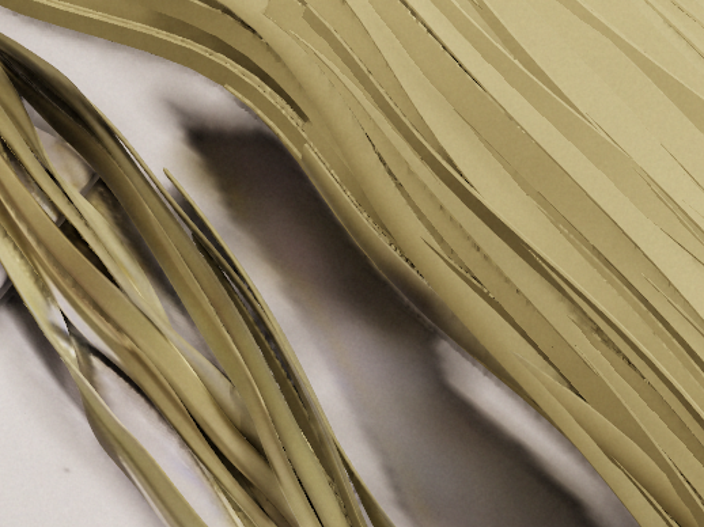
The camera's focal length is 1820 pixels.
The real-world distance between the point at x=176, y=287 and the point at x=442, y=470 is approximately 21.1 centimetres.
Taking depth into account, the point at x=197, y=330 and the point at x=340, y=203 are 13.1 centimetres apart.
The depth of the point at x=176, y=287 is 119.0 centimetres.
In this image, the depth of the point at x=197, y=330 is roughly 119.5 centimetres.
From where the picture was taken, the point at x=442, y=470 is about 116.6 centimetres away.
